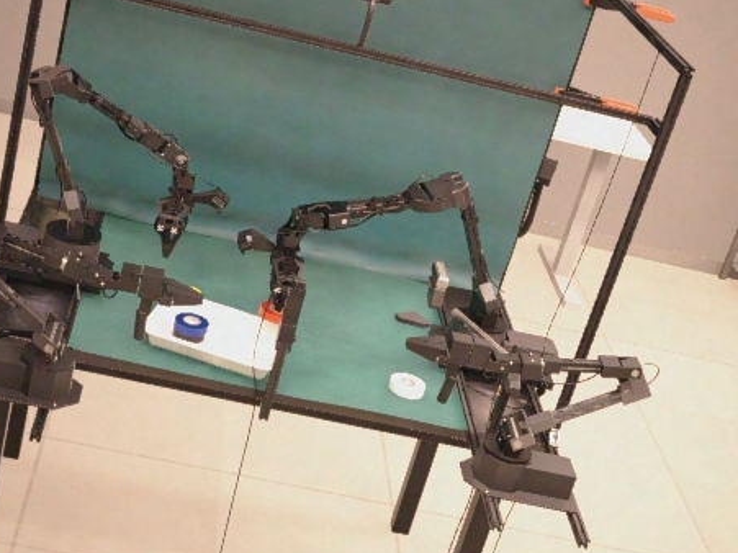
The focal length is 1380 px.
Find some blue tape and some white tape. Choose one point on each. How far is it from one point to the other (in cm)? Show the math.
Blue tape: at (193, 328), depth: about 288.8 cm
White tape: at (409, 390), depth: about 293.0 cm
Gap across the image: about 47.5 cm
Depth gap = 293.0 - 288.8 = 4.2 cm
Straight-line distance = sqrt(gap across the image^2 + depth gap^2) = sqrt(47.5^2 + 4.2^2) = 47.7 cm
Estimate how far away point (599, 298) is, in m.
2.75
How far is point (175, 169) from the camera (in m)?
2.94
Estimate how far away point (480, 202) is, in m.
3.45
